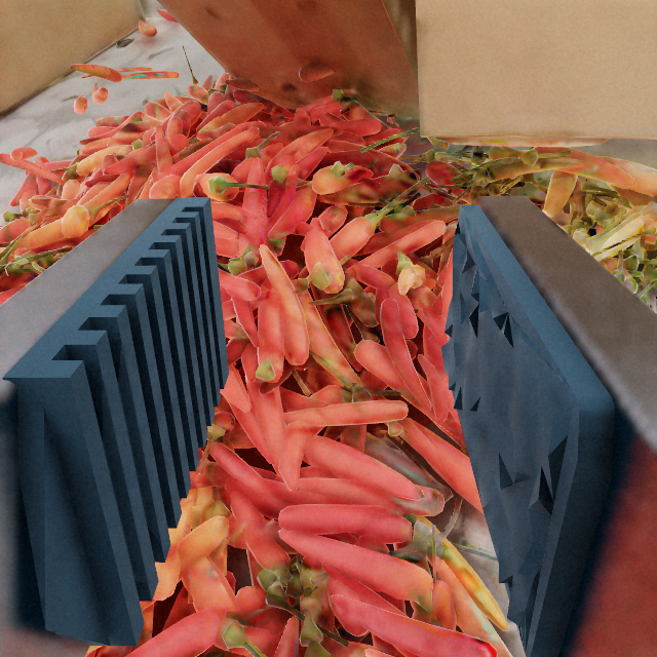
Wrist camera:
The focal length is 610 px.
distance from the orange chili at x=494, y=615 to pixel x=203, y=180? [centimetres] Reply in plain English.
Measured point to point, the orange chili at x=494, y=615 and pixel x=203, y=180 are 20.8 centimetres apart.
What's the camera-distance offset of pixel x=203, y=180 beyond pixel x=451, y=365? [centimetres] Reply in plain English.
The front-to-back separation from pixel x=451, y=365 back to pixel x=203, y=180 is 20.1 centimetres.
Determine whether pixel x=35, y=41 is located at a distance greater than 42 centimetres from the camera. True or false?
true
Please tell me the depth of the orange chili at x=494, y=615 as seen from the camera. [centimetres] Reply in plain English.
From the viewpoint of this photo, the orange chili at x=494, y=615 is 18.2 centimetres away.
